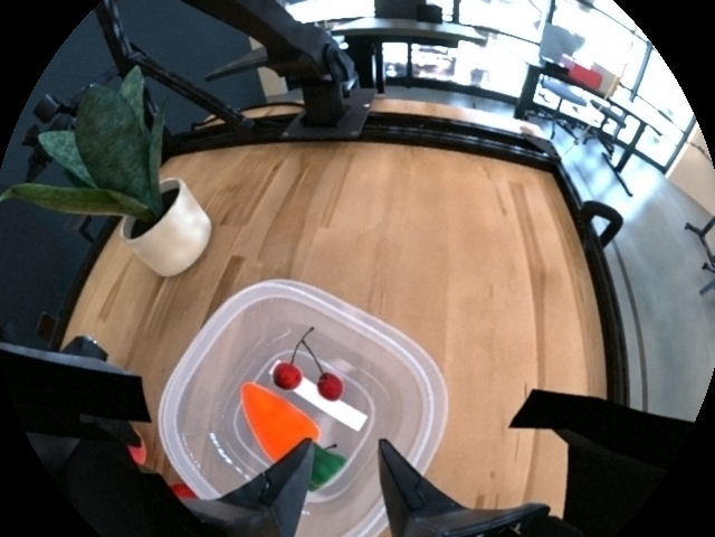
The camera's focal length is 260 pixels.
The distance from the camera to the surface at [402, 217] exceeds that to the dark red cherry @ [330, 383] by 4.1 inches.
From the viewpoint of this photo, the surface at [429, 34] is 16.9 inches away.
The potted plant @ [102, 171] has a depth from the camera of 4.9 inches.
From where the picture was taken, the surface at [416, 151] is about 12.9 inches away.
